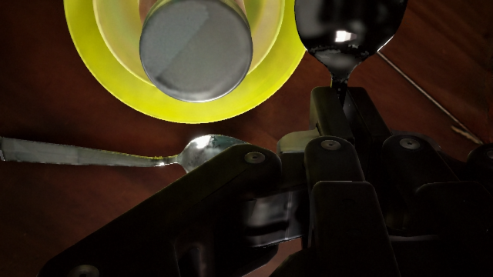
> How far should I advance the hand so its fingertips are level with the silver spoon at <26, 151>? Give it in metres. Number only.
0.13
> which way in the cam pic up or down so the jaws face the silver spoon at <26, 151>
down
> Should the TCP slide left or right to align with the silver spoon at <26, 151>?
left
